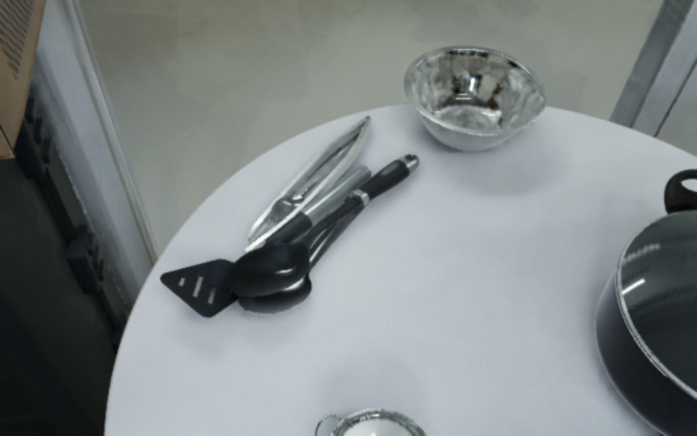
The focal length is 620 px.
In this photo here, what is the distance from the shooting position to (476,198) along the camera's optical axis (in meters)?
0.839

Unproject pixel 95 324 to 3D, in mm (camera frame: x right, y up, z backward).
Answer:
(-462, -194, -1127)

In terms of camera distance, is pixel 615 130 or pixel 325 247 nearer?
pixel 325 247

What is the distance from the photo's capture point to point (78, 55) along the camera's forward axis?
909mm

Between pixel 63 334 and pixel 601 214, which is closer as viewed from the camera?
pixel 601 214

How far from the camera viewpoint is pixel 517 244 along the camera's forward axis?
790mm

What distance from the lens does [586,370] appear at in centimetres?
68.0

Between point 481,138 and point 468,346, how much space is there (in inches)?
11.47

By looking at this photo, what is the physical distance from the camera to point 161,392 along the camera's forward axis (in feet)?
2.121

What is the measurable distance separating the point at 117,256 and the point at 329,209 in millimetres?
650

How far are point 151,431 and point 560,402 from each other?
0.423 meters

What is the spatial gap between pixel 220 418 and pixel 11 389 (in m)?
0.432

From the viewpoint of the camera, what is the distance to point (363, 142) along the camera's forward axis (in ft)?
2.920

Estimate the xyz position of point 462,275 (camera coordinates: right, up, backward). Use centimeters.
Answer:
(13.9, -7.0, -75.6)

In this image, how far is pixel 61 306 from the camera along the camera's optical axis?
3.145 feet

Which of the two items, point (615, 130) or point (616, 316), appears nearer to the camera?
point (616, 316)

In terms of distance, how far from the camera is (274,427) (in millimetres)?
627
